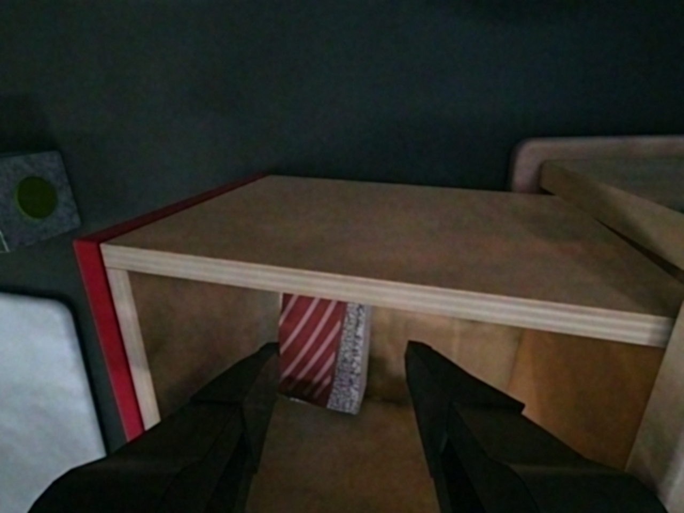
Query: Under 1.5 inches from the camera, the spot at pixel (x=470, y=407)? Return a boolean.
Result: false
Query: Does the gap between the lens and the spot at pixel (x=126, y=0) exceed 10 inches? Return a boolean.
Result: false
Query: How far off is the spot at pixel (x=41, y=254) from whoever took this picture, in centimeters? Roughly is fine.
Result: Maybe 19 centimeters.
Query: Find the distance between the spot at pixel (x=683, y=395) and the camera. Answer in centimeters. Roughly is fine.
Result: The camera is 5 centimeters from the spot at pixel (x=683, y=395).
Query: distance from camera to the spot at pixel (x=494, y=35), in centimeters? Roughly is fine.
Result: It's about 13 centimeters away.
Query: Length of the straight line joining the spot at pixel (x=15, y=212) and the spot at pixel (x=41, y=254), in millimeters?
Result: Around 52 millimeters, point to point.
